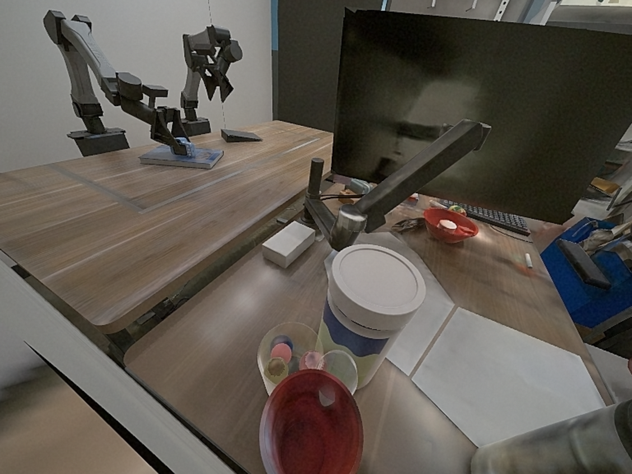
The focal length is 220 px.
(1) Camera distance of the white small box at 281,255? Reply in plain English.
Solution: From the lens, the white small box at 281,255 is about 20.3 inches away.
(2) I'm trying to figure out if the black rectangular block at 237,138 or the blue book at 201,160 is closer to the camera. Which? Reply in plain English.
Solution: Weighing the black rectangular block at 237,138 against the blue book at 201,160 for camera distance, the nearer is the blue book.
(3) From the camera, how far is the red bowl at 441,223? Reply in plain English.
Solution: The camera is separated from the red bowl at 441,223 by 28.3 inches.
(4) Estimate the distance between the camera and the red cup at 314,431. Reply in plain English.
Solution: From the lens, the red cup at 314,431 is about 11.7 inches away.
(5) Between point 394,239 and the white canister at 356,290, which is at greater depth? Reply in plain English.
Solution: Of point 394,239 and the white canister at 356,290, the one with the larger depth is point 394,239.
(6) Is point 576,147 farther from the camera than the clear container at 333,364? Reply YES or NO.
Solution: YES
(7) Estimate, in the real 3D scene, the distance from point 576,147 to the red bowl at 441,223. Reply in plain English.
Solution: A straight line from point 576,147 to the red bowl at 441,223 would be 13.0 inches long.
